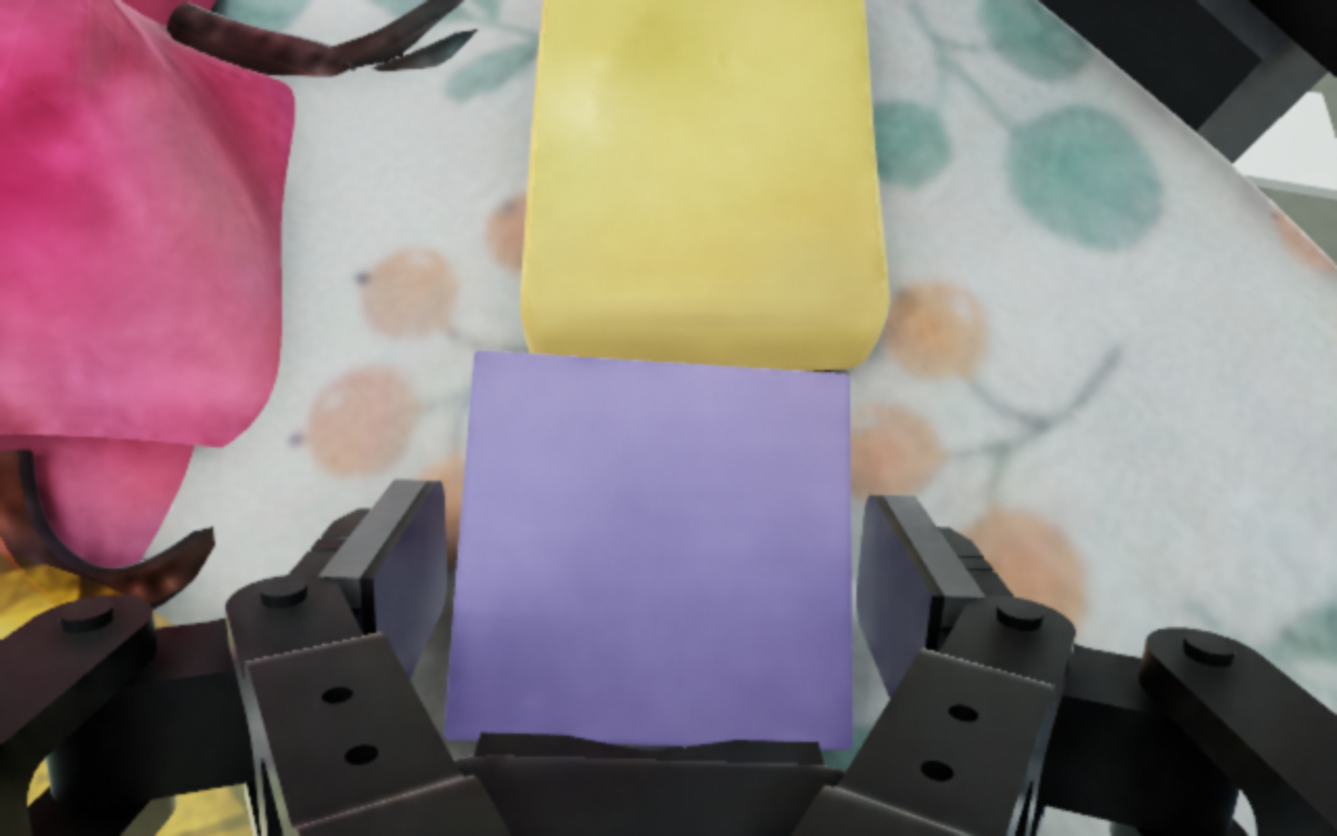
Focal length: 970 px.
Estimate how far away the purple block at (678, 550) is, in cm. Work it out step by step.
True size: about 5.2 cm
Edge pixels: (457, 545), (852, 555)
Apparent size = sqrt((852 - 457)^2 + (555 - 545)^2) = 395 px
Depth = focal length * true size / apparent size = 970 * 5.2 / 395 = 12.8 cm
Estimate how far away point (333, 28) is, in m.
0.211
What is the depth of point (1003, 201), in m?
0.201
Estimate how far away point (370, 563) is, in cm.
11.9
